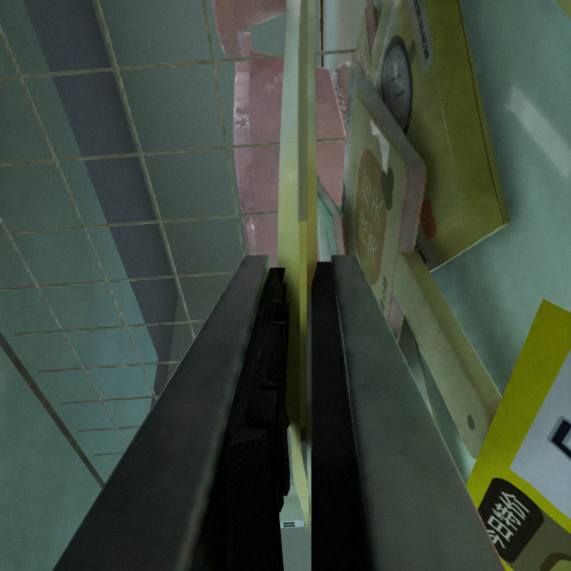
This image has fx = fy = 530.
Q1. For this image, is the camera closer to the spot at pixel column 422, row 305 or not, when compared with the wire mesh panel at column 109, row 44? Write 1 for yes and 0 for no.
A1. 1

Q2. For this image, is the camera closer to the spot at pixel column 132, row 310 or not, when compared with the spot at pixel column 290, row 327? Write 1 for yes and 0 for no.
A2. 0

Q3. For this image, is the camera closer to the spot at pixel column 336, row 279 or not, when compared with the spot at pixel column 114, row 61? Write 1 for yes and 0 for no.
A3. 1

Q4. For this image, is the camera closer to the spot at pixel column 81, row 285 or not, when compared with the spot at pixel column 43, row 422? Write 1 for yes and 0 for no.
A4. 0

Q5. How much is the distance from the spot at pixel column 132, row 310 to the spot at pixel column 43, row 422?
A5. 35.5 cm

